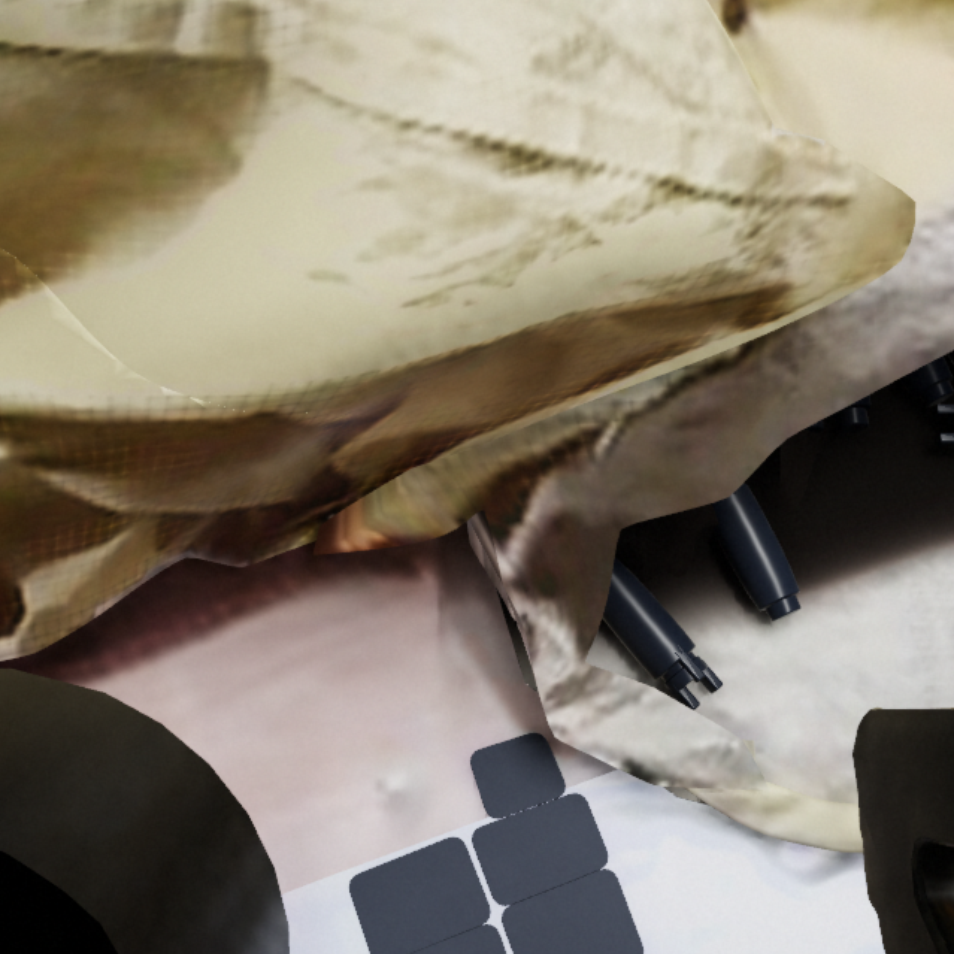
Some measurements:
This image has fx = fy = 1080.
After going 0.09 m forward, am I still short of the surface at (587, 593)?
Yep.

I'm trying to aim at the surface at (535, 126) — tell me the sideways and up/down shift.
0.016 m right; 0.080 m up.

How far ahead of the fingertips is the surface at (535, 126), measured along the gripper's pointing direction?
Roughly 0.112 m.

does the gripper need to shift left to line up with the surface at (587, 593)
Nope.

